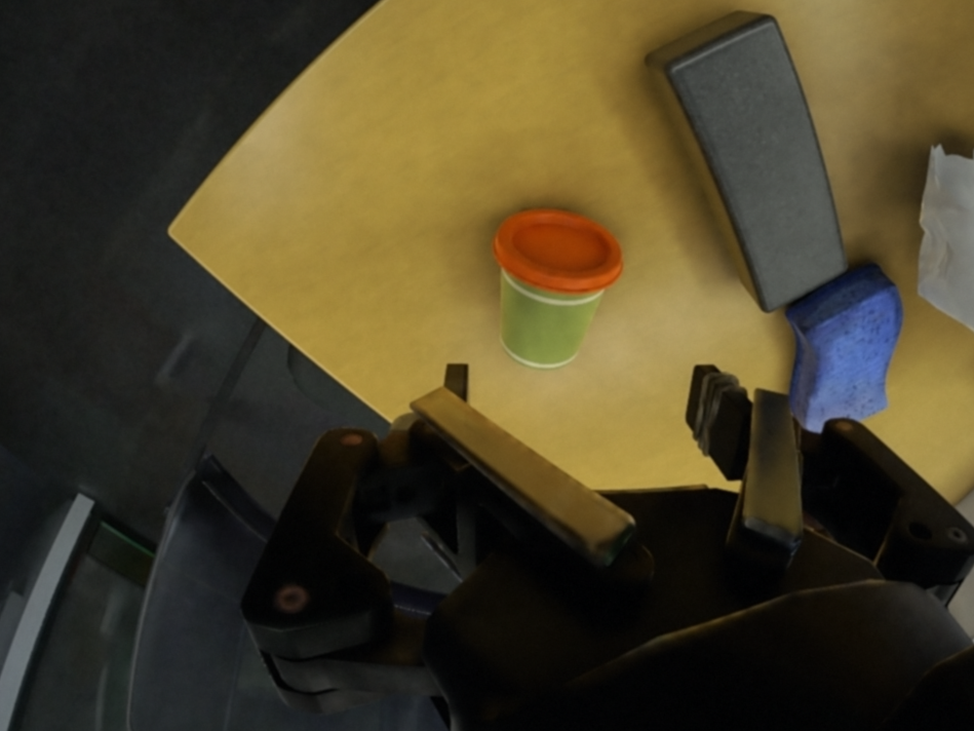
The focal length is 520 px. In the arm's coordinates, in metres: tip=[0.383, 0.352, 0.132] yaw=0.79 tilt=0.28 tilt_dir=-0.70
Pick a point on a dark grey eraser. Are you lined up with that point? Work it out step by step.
Dark grey eraser: pixel (770, 218)
Where the gripper would land: (564, 323)
Offset right in the picture ≈ 0.084 m
Offset up in the picture ≈ 0.044 m
Picture right, in the arm's axes = (cos(yaw), sin(yaw)) = (cos(0.79), sin(0.79)) = (0.704, 0.710)
Picture up, in the arm's axes = (-sin(yaw), cos(yaw)) = (-0.710, 0.704)
Move = offset right * picture right + offset up * picture up = 0.084 * (0.704, 0.710) + 0.044 * (-0.710, 0.704) = (0.028, 0.091) m
Target = tip + move = (0.383, 0.352) + (0.028, 0.091) = (0.411, 0.443) m
Length of the move = sqrt(0.028^2 + 0.091^2) = 0.095 m
Lined up (within 0.02 m)? 0.095 >= 0.02, so no
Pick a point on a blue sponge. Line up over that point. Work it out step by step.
Blue sponge: pixel (851, 313)
Where the gripper would land: (564, 323)
Offset right in the picture ≈ 0.160 m
Offset up in the picture ≈ -0.006 m
Picture right, in the arm's axes = (cos(yaw), sin(yaw)) = (cos(0.79), sin(0.79)) = (0.704, 0.710)
Picture up, in the arm's axes = (-sin(yaw), cos(yaw)) = (-0.710, 0.704)
Move = offset right * picture right + offset up * picture up = 0.160 * (0.704, 0.710) + (-0.006) * (-0.710, 0.704) = (0.117, 0.109) m
Target = tip + move = (0.383, 0.352) + (0.117, 0.109) = (0.500, 0.461) m
Length of the move = sqrt(0.117^2 + 0.109^2) = 0.160 m
Lined up before the move (within 0.02 m)? 0.160 >= 0.02, so no
